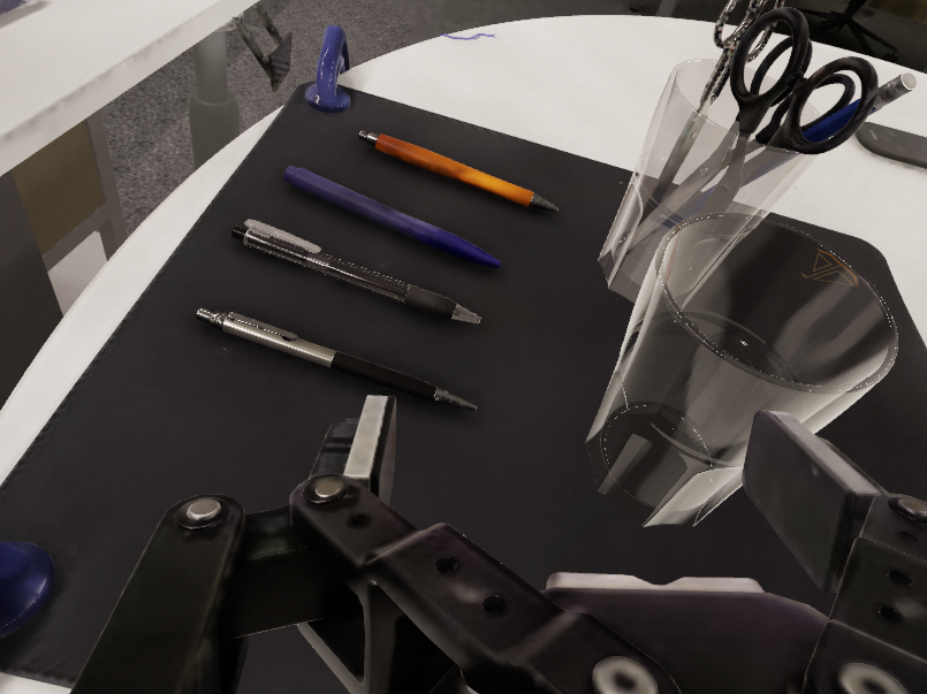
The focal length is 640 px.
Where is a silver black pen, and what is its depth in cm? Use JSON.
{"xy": [416, 390], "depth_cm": 28.5}
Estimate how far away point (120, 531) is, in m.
0.226
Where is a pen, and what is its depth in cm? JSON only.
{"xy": [415, 296], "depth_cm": 31.9}
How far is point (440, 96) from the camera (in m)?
0.475
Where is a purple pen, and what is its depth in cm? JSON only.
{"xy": [461, 251], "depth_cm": 35.1}
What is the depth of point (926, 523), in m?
0.106
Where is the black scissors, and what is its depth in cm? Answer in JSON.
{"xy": [791, 130], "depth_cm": 27.1}
